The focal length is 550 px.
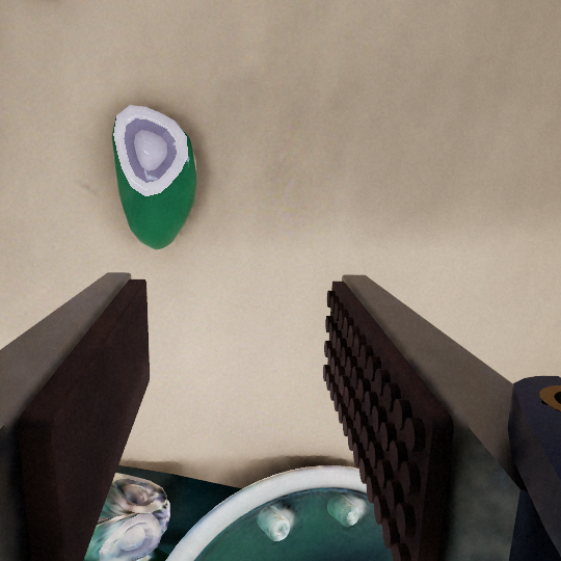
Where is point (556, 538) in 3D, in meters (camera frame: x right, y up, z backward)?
(0.016, -0.015, -0.032)

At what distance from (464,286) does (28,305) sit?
0.477 feet

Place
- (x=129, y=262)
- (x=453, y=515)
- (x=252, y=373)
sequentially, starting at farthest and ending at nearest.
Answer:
(x=252, y=373), (x=129, y=262), (x=453, y=515)

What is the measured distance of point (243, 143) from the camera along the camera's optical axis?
157mm

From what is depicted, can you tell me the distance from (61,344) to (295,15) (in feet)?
0.38

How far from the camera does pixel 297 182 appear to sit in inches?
6.48

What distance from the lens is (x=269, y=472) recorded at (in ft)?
0.72

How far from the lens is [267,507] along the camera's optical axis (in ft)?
0.66

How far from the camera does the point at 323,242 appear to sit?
0.17 m

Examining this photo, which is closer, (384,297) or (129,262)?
(384,297)

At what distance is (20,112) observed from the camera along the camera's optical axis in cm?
14.4

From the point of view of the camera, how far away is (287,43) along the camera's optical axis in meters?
0.15

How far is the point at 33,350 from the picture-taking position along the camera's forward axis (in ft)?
0.20

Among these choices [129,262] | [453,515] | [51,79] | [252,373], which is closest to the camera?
[453,515]

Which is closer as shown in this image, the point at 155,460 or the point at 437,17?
the point at 437,17

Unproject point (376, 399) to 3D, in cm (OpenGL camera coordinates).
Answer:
(1.2, -1.5, -6.8)

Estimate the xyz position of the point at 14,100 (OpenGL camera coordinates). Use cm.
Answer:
(-7.1, 4.8, -14.2)

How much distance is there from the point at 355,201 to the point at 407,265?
0.03 meters

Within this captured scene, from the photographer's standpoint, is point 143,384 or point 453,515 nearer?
point 453,515

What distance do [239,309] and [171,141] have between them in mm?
61

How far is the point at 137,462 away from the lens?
0.21 metres

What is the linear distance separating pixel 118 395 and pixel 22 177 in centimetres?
10.3

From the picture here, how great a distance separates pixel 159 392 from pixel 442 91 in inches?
5.27
